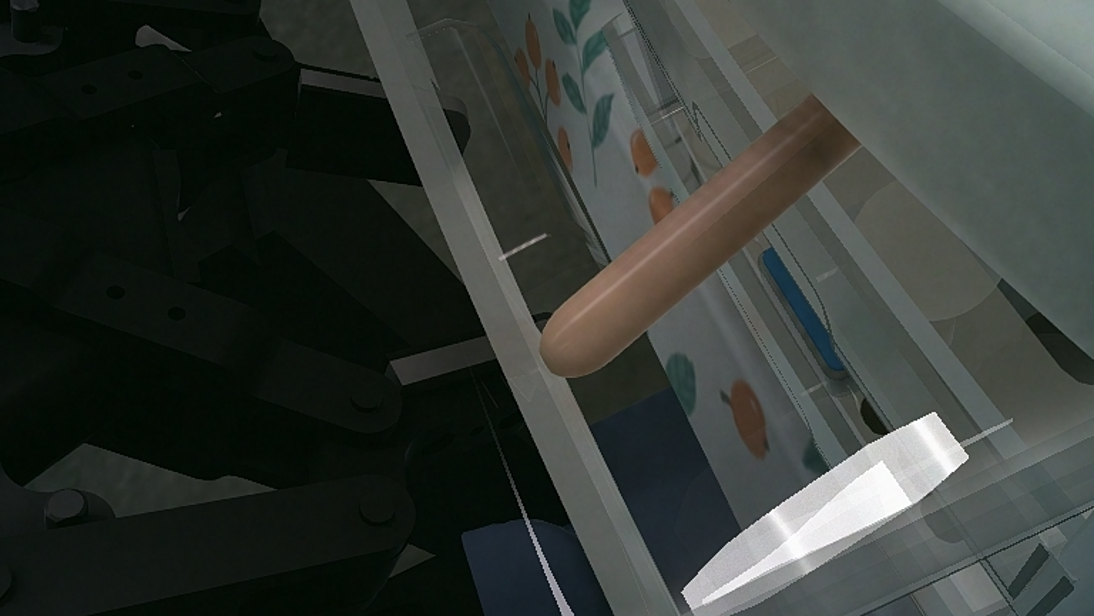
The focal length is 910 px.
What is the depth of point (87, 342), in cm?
13.2
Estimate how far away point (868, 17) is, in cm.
8.1
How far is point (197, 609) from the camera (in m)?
0.119
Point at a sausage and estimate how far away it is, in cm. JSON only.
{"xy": [631, 290], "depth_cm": 14.1}
